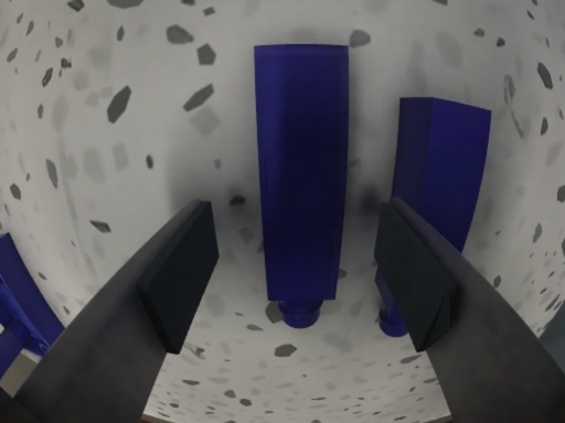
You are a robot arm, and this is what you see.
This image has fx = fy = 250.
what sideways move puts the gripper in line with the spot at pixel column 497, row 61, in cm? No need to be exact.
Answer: right: 11 cm
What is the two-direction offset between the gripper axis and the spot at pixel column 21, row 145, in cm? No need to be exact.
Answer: left: 19 cm, up: 4 cm
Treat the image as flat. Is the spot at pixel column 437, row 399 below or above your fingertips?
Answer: below
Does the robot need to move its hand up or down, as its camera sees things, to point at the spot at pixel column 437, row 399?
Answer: down
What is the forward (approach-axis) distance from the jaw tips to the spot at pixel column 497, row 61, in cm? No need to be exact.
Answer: ~4 cm
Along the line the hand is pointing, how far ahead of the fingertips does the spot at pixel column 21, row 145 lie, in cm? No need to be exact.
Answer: ~4 cm
